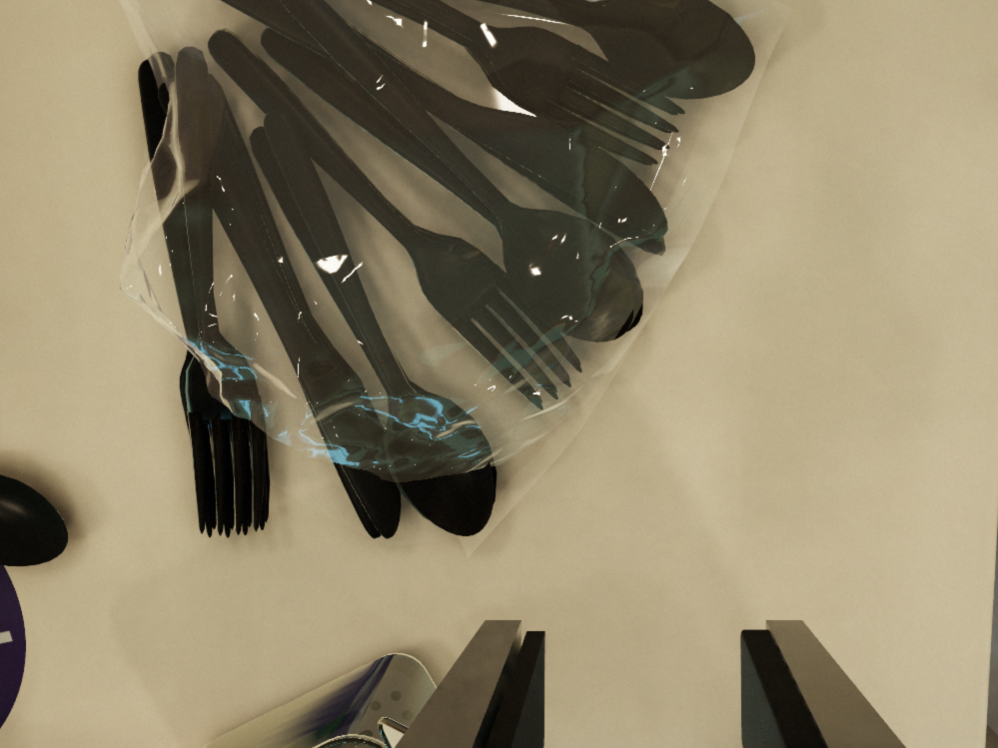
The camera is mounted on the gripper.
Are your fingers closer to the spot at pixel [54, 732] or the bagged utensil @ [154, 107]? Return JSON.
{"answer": "bagged utensil @ [154, 107]"}
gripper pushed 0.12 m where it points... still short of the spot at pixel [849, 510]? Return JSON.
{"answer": true}
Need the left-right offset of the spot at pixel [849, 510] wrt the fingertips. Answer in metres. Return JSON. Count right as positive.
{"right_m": 0.074}
